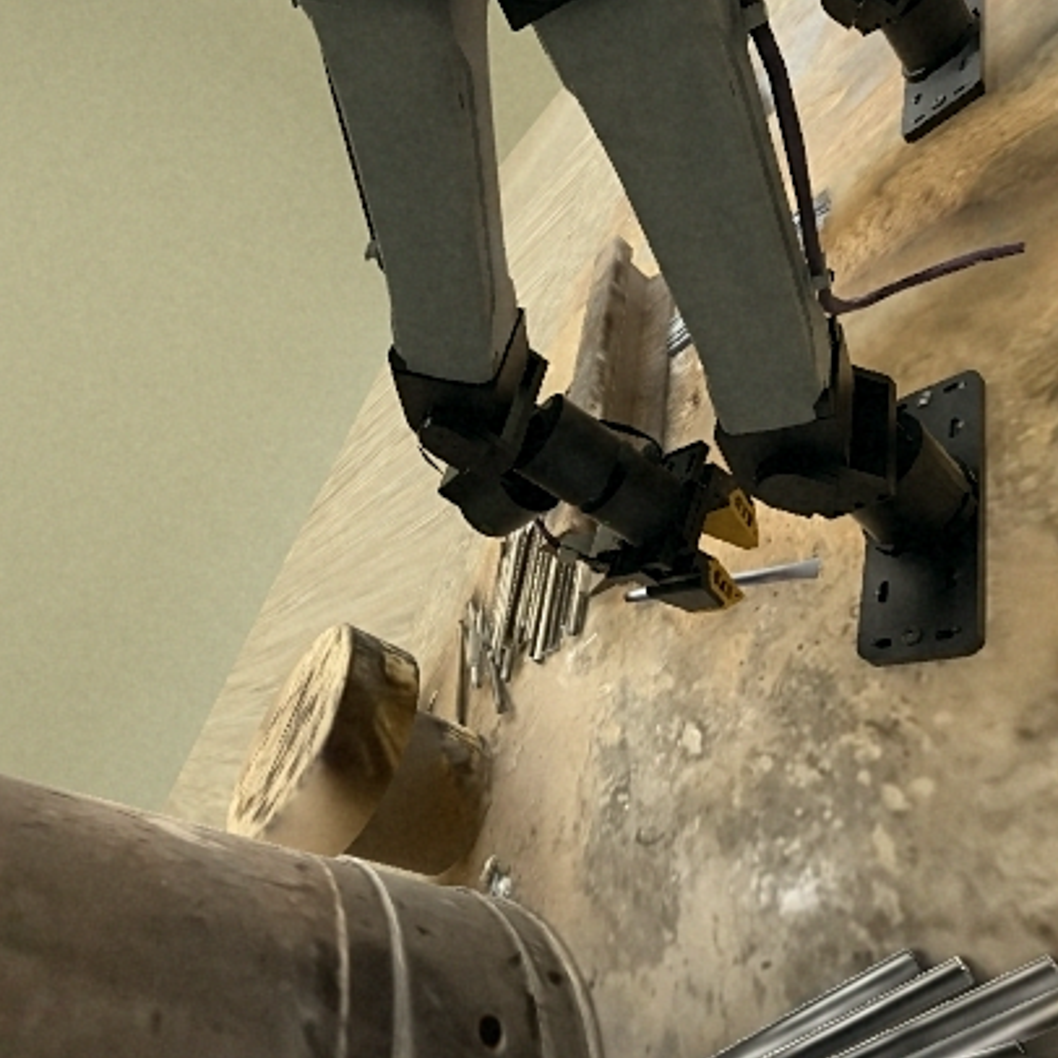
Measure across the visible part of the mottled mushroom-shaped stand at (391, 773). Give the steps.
Real size ~ 24.5 cm
Opposite edges: (265, 716), (482, 815)
Apparent size = sqrt((482 - 265)**2 + (815 - 716)**2) = 239 px
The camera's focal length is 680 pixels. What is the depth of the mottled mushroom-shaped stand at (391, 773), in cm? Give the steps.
Depth = focal length * real size / apparent size = 680 * 24.5 / 239 = 69.7 cm
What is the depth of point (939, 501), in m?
0.385
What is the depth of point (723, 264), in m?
0.279
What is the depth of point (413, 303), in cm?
33.4
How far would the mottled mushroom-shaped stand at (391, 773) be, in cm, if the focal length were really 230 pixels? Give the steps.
Depth = focal length * real size / apparent size = 230 * 24.5 / 239 = 23.6 cm
